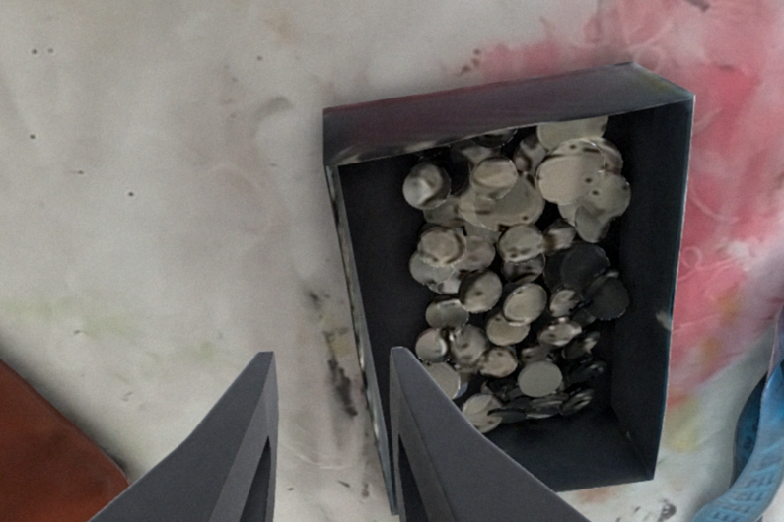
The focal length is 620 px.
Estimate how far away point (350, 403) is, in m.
0.210
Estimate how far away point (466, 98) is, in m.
0.155
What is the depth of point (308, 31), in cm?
15.6
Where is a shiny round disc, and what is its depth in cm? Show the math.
Location: (438, 242)
Edges: (417, 246), (466, 246)
Size in pixels = 466 - 417 = 49 px
True size: about 1.4 cm
Depth = focal length * true size / size in pixels = 620 * 1.4 / 49 = 17.7 cm
